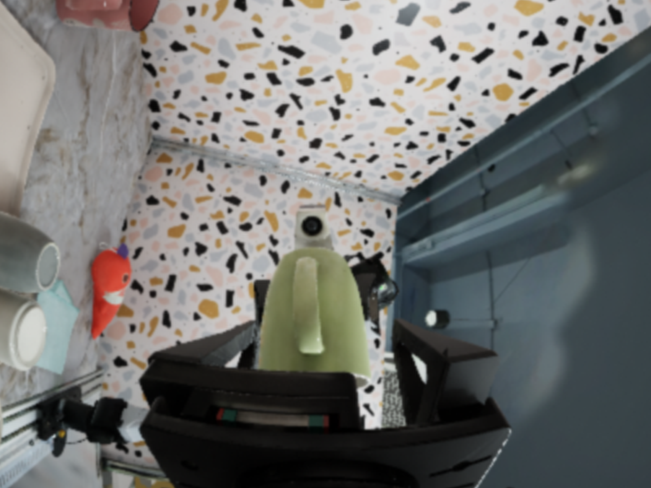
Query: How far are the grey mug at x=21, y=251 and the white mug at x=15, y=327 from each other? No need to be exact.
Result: 3in
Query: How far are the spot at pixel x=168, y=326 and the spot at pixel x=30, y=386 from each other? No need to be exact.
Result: 20in
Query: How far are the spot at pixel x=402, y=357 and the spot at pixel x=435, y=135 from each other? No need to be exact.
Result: 32in
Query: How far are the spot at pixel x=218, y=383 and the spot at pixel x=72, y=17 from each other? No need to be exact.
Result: 16in
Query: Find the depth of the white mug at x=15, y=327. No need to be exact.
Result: 7in
